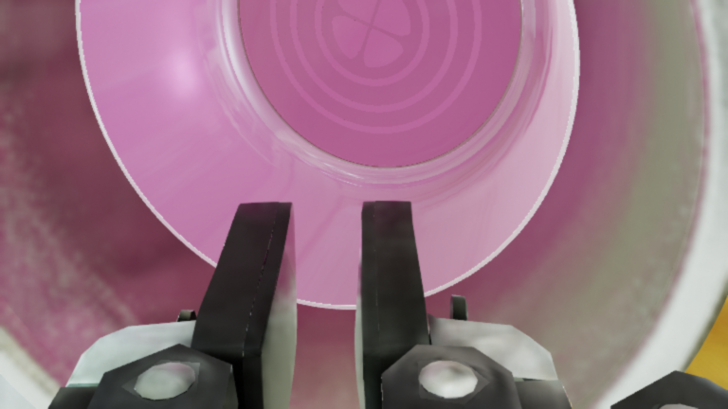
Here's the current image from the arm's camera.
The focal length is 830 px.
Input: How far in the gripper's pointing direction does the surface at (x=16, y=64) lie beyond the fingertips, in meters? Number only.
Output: 0.100
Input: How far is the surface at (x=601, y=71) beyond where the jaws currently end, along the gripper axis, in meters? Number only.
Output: 0.090
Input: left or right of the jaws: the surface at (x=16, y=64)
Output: left
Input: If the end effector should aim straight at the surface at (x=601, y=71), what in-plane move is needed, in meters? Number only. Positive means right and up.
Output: (0.061, 0.003)
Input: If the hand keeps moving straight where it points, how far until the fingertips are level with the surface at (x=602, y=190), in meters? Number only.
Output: 0.077
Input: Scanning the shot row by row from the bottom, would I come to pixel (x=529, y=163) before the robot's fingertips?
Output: no
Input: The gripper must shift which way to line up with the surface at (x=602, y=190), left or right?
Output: right
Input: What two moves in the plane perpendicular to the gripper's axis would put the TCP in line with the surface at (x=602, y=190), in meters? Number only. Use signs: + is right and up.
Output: (0.061, -0.022)
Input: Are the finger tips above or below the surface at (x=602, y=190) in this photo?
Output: below
